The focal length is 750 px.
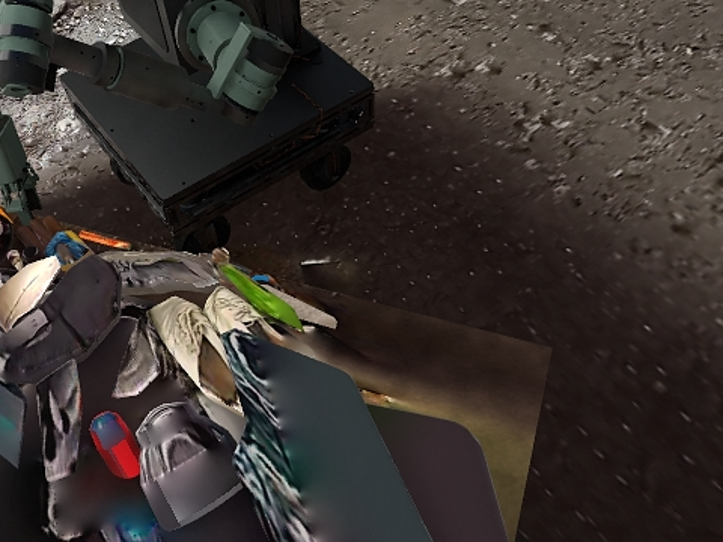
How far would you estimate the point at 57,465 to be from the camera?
1017 mm

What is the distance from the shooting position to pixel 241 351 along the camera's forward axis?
1105mm

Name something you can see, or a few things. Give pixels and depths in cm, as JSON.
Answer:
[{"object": "grey rounded container", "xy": [189, 458], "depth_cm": 97.4}]

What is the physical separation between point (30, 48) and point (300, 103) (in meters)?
0.797

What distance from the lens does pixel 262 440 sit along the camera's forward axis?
1019 mm

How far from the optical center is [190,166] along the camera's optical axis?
5.309 ft

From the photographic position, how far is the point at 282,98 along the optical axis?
1.742 meters

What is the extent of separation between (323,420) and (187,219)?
77.1 cm

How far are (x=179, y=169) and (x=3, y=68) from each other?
2.057ft

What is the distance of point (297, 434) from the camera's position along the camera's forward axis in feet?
3.363

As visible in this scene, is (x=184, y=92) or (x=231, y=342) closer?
(x=231, y=342)

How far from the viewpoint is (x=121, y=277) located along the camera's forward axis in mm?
1237

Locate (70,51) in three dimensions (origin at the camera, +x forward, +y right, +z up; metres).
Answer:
(1.058, -0.422, 0.317)

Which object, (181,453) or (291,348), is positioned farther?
(291,348)

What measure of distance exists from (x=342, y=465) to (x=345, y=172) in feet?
3.869

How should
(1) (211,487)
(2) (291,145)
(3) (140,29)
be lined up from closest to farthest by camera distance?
(1) (211,487) → (3) (140,29) → (2) (291,145)

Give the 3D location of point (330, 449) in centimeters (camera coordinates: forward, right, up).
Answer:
(101.3, -4.2, -24.3)

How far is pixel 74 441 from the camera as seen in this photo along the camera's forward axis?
40.94 inches
